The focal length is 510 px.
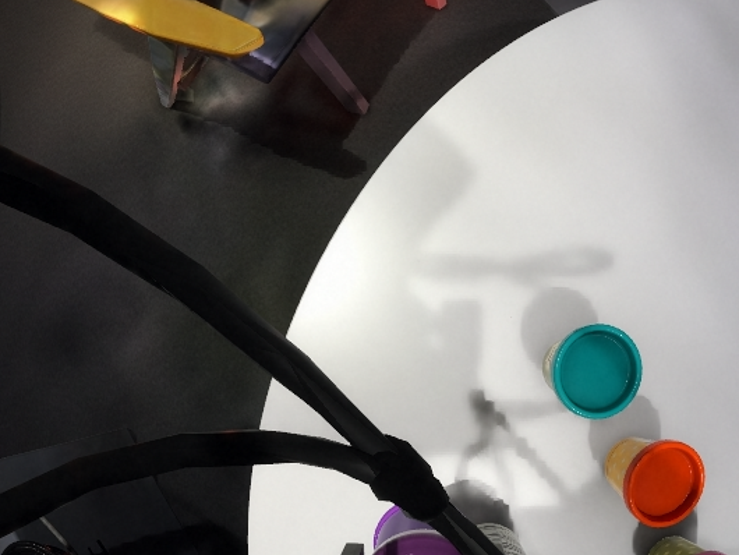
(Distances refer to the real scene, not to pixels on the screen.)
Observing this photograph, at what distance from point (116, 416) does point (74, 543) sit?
15.92 inches

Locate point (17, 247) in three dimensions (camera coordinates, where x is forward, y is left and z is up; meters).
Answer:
(1.157, 0.945, 0.092)

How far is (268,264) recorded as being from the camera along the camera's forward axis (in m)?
1.081

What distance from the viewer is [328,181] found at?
43.04 inches

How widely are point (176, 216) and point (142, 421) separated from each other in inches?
18.44

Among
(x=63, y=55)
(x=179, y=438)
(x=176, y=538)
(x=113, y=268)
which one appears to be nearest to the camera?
(x=179, y=438)

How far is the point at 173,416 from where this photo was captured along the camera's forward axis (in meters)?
1.058

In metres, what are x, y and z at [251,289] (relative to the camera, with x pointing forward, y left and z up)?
(1.078, 0.251, -0.024)

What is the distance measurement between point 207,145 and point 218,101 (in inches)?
4.54

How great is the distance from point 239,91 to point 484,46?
58.4 centimetres

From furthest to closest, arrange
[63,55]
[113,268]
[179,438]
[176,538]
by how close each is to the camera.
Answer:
[63,55] > [113,268] > [176,538] > [179,438]

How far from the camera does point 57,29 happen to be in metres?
1.247

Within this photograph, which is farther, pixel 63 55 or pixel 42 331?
pixel 63 55

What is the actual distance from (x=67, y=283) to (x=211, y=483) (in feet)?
1.953

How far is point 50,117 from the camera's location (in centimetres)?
120.0

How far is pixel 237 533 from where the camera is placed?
1.011 m

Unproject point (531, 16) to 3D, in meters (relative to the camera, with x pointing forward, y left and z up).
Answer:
(1.109, -0.382, 0.650)

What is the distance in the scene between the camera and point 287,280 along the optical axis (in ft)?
3.518

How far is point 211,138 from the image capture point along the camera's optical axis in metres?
1.135

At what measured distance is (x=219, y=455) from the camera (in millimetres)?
66

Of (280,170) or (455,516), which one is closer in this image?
(455,516)

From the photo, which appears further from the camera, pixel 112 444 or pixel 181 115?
pixel 181 115

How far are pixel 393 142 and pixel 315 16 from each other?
1.322 feet
